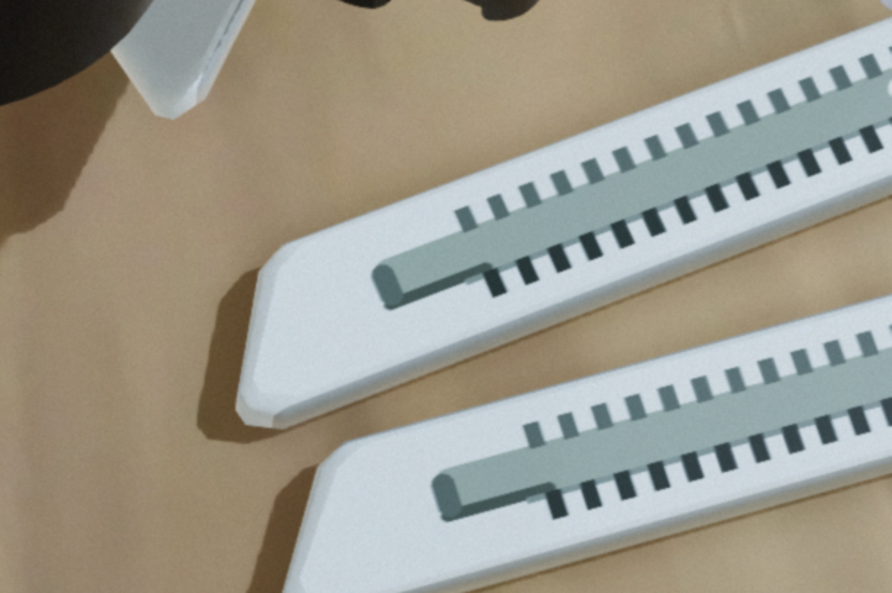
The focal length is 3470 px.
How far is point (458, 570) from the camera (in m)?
0.460
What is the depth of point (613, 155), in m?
0.484
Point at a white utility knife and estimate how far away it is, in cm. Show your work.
Location: (600, 203)
Opposite edges: (539, 149), (599, 306)
Size in pixels = √((599 - 539)² + (306 - 149)²) = 168 px
Physical size ≈ 2.3 cm
Depth = focal length · physical size / size in pixels = 3470 · 2.3 / 168 = 47.5 cm
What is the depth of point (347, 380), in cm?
47.0
